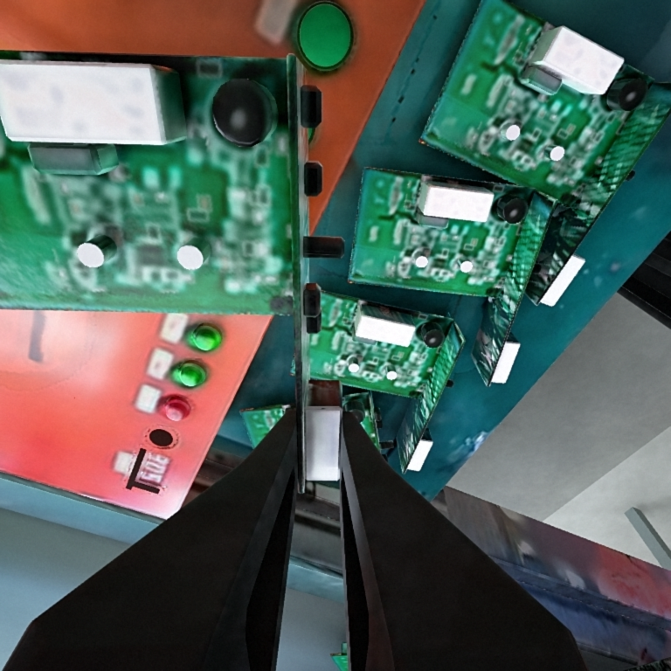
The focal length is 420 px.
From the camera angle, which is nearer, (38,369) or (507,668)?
(507,668)

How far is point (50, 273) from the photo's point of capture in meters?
0.106

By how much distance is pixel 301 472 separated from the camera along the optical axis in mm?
112

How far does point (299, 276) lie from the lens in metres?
0.085

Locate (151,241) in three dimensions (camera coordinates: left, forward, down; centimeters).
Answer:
(4.5, 10.2, -2.3)

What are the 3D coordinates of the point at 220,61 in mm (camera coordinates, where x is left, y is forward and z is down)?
(23, 84, -55)

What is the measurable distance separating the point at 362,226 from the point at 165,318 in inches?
4.05

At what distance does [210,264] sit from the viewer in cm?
10.5

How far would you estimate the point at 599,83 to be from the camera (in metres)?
0.166

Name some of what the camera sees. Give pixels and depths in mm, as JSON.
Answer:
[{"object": "green circuit board", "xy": [407, 362], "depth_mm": 248}]

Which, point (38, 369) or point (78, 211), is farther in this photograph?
point (38, 369)

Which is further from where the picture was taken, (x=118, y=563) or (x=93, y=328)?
(x=93, y=328)

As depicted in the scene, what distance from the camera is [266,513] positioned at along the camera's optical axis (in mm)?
67

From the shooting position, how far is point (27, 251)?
103mm

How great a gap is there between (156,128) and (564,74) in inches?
6.48

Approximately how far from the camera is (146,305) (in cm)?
11.1

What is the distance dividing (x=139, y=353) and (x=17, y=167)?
0.294ft
